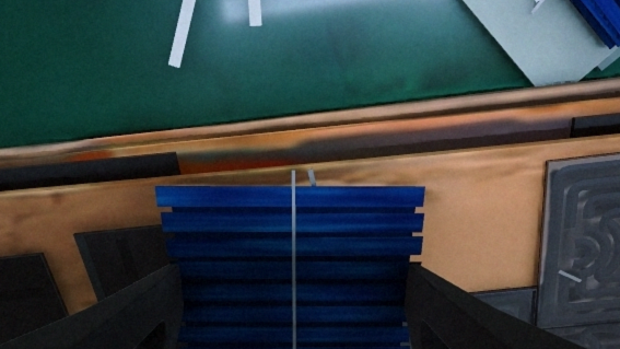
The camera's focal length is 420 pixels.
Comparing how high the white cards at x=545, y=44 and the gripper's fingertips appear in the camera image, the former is higher.
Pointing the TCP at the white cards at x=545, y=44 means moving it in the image up.
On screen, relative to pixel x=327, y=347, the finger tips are higher.
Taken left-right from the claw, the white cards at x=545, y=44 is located 0.105 m right.
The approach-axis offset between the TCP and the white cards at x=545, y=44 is 0.090 m.
